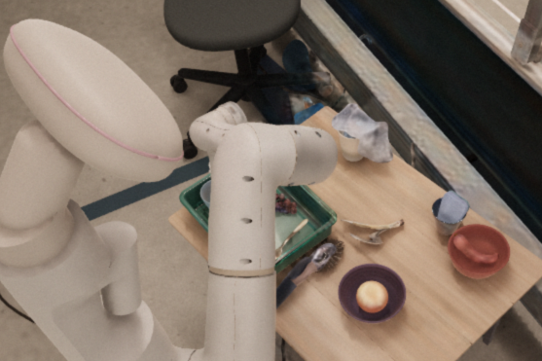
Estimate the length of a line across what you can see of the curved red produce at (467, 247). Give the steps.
Real span ≈ 11.2 cm
Endpoints: (453, 240), (494, 261)
Apparent span = √((494 - 453)² + (261 - 240)²) = 46 px
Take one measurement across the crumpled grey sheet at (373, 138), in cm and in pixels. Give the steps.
Real span ≈ 18.6 cm
Endpoints: (344, 109), (392, 157)
Apparent span = √((392 - 344)² + (157 - 109)²) = 68 px
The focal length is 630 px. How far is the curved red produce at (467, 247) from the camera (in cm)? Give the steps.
Depth = focal length × real span / apparent span = 630 × 11.2 / 46 = 153.4 cm
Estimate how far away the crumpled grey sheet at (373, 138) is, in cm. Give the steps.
Depth = focal length × real span / apparent span = 630 × 18.6 / 68 = 172.3 cm
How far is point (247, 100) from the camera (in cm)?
246.0
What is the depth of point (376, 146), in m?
1.67
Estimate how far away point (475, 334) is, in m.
1.44
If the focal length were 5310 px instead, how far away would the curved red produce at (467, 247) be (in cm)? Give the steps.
Depth = focal length × real span / apparent span = 5310 × 11.2 / 46 = 1292.9 cm
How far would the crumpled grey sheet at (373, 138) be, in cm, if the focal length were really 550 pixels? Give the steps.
Depth = focal length × real span / apparent span = 550 × 18.6 / 68 = 150.4 cm
